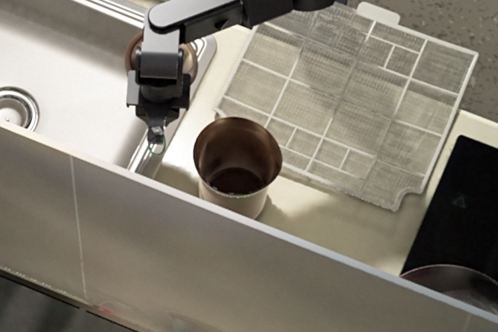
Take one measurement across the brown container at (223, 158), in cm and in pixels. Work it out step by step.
Physical size ≈ 15.0 cm
Opposite edges: (193, 146), (275, 179)
Size in the image = √((275 − 193)² + (179 − 146)²) = 88 px
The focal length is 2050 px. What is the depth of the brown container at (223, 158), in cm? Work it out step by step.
Distance from the camera = focal length × physical size / size in the image = 2050 × 15.0 / 88 = 349.4 cm
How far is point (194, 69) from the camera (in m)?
3.393
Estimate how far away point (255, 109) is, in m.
3.669
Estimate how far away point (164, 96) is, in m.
3.242
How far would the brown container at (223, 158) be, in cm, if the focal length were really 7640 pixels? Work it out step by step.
Distance from the camera = focal length × physical size / size in the image = 7640 × 15.0 / 88 = 1302.3 cm
